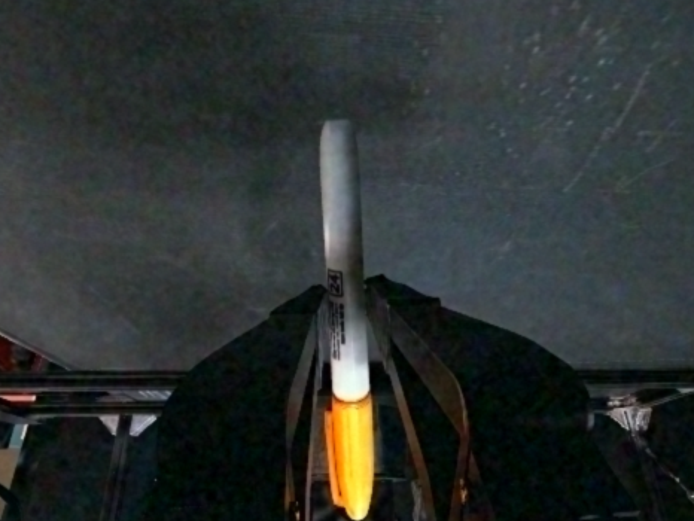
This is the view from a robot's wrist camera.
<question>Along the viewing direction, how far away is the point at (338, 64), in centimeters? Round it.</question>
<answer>17 centimeters or so.</answer>
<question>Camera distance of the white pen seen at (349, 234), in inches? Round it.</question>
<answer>Looks like 5 inches.</answer>
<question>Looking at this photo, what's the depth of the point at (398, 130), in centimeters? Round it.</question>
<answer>Its depth is about 20 centimeters.</answer>
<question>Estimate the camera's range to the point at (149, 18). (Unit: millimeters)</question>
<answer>150 millimeters.</answer>
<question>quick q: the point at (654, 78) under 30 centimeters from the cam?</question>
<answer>yes</answer>
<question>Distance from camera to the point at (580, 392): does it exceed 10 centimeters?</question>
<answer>no</answer>
